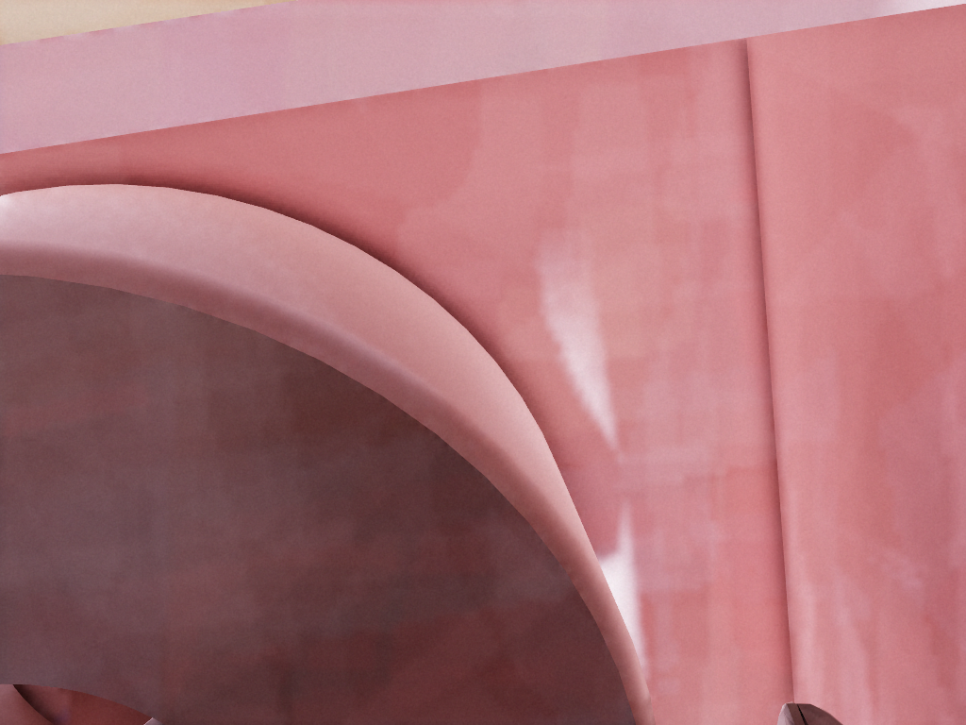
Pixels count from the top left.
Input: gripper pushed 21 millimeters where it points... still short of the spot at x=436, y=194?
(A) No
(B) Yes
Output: B
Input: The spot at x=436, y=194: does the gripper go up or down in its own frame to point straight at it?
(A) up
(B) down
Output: A
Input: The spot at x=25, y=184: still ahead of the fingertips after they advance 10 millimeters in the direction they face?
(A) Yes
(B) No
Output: A
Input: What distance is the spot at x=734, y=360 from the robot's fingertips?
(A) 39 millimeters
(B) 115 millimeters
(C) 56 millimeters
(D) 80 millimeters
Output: C
